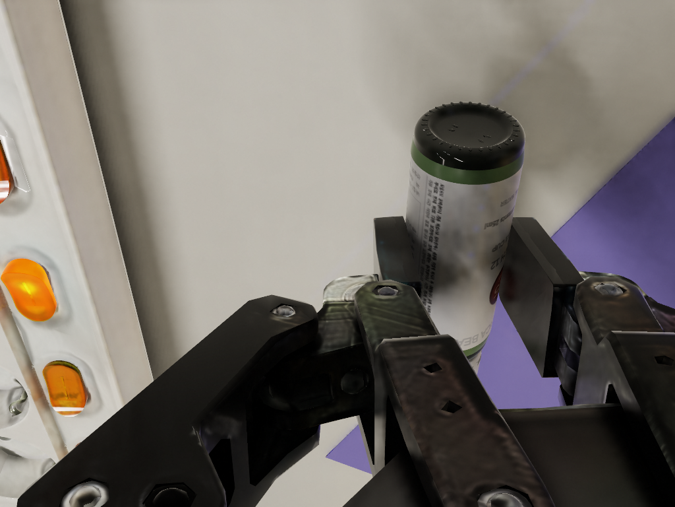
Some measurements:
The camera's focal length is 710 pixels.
Q1. Work out how far the spot at pixel (25, 394) is from the spot at pixel (563, 327). Give it in mm. Answer in a sentence.
A1. A straight line from the spot at pixel (25, 394) to the spot at pixel (563, 327) would be 188 millimeters long.

Q2. What distance separates the spot at pixel (112, 500) from the spot at pixel (45, 498), in mm? Answer in a sentence.
A2. distance from the spot at pixel (112, 500) to the spot at pixel (45, 498) is roughly 8 millimeters

Q3. I'd like the distance from the camera to the spot at pixel (489, 34). Give it in mm. Answer in a sentence.
A3. The spot at pixel (489, 34) appears at a camera distance of 184 millimeters.

Q4. Nearer to camera: the spot at pixel (45, 498), or the spot at pixel (100, 140)? Answer in a sentence.
A4. Of the spot at pixel (45, 498) and the spot at pixel (100, 140), nearest the camera position is the spot at pixel (45, 498).

Q5. From the spot at pixel (208, 205), how far is the spot at pixel (489, 34), in mm? Answer in a sentence.
A5. The distance of the spot at pixel (208, 205) from the spot at pixel (489, 34) is about 98 millimeters.

Q6. Could you estimate how much farther the spot at pixel (208, 205) is from the camera than the spot at pixel (112, 500), in mm? Answer in a sentence.
A6. The front-to-back separation from the spot at pixel (112, 500) back to the spot at pixel (208, 205) is 141 millimeters.

Q7. Give me the range from the camera to the spot at pixel (25, 394). Give it in mm. Answer in a sentence.
A7. Measured from the camera, the spot at pixel (25, 394) is 242 millimeters away.

Q8. What's the range from the camera to the spot at pixel (563, 327), in mm? Answer in a sentence.
A8. The image puts the spot at pixel (563, 327) at a depth of 135 millimeters.

